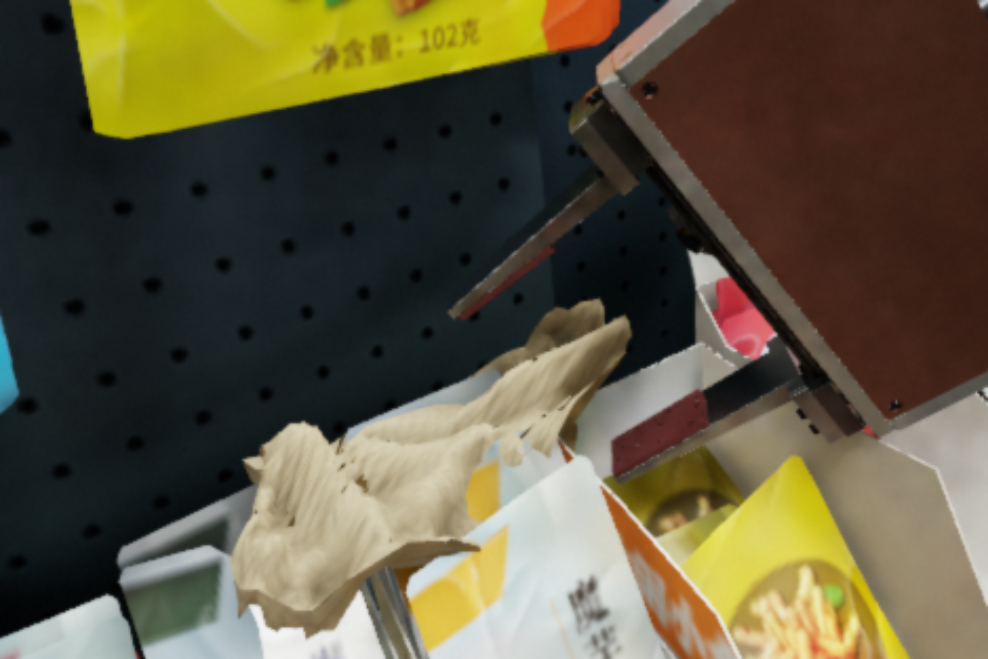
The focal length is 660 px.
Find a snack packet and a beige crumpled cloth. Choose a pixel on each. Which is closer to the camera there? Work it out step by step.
Snack packet: at (100, 647), depth ≈ 21.0 cm
Beige crumpled cloth: at (357, 523), depth ≈ 18.7 cm
Depths: 18.7 < 21.0
Closer to the camera: beige crumpled cloth
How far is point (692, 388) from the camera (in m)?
0.298
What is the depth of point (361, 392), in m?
0.298
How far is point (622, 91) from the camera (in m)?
0.182
